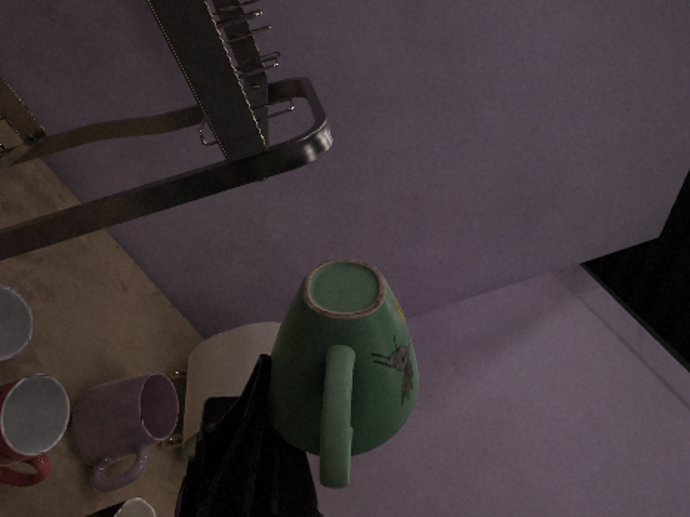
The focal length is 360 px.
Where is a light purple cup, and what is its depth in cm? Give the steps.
Position in the image: (107, 431)
Edge pixels: (108, 382), (146, 464)
Span in pixels = sqrt((146 - 108)^2 + (464 - 382)^2) = 90 px
Physical span ≈ 12.0 cm
Distance from the camera = focal length * physical span / span in pixels = 360 * 12.0 / 90 = 48.0 cm
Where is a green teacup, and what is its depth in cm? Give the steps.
Position in the image: (345, 311)
Edge pixels: (277, 432), (398, 303)
Span in pixels = sqrt((398 - 277)^2 + (432 - 303)^2) = 177 px
Physical span ≈ 8.4 cm
Distance from the camera = focal length * physical span / span in pixels = 360 * 8.4 / 177 = 17.1 cm
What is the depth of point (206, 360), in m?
0.66
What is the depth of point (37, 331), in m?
0.45
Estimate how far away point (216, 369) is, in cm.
64.0
